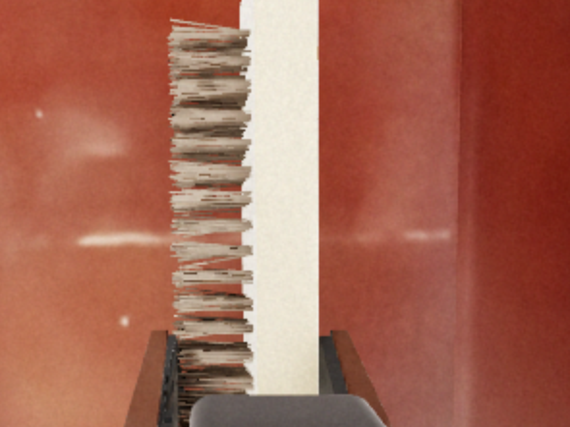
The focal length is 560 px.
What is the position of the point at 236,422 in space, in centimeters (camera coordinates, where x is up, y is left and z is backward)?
(-2.4, 0.6, -6.1)

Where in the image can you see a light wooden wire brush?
[292, 321]

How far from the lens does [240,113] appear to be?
0.466ft

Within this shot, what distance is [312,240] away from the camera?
13.7 centimetres

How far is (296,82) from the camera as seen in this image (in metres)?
0.14

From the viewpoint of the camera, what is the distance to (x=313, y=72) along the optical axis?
0.14m

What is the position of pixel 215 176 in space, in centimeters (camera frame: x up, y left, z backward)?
(0.9, 1.9, -14.7)

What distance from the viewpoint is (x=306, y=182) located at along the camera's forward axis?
0.14 meters

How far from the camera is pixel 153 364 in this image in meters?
0.12

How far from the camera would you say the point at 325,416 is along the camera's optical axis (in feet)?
0.21

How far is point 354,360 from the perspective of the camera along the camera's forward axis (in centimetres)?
13.1
